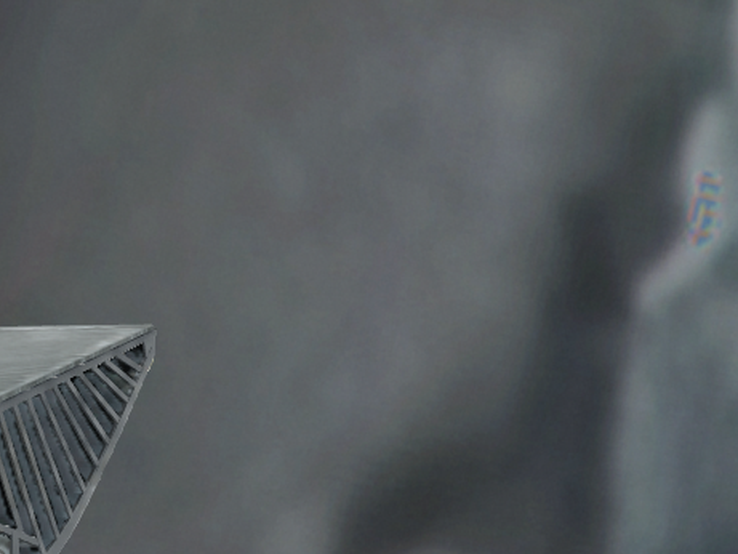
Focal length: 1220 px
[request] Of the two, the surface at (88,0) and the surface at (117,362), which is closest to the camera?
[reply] surface at (117,362)
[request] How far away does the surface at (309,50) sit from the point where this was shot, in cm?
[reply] 34.6
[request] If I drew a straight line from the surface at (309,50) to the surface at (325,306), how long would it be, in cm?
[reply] 7.4
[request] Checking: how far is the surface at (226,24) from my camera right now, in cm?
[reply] 34.1
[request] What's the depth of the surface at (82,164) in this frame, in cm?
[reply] 33.8
